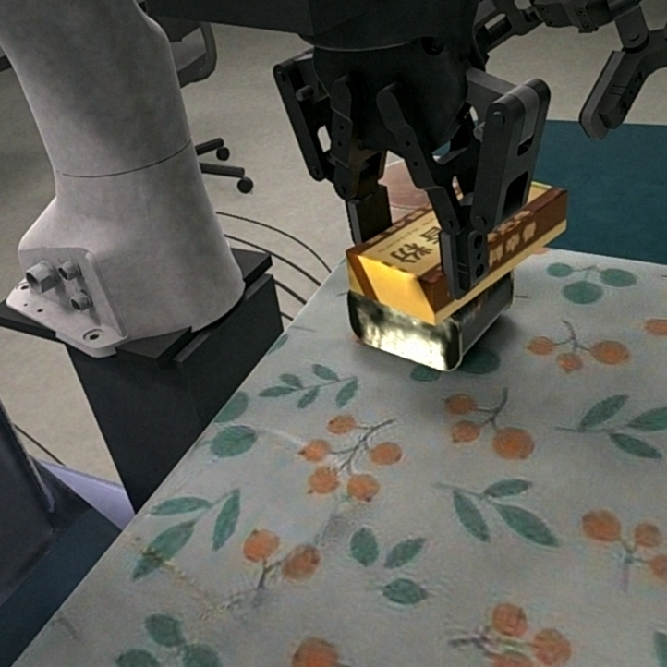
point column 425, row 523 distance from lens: 16.4 in
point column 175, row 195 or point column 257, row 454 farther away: point column 175, row 195
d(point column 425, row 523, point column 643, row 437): 6.0 in
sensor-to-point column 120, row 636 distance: 15.0 in
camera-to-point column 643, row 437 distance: 17.8 in
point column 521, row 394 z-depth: 19.6 in
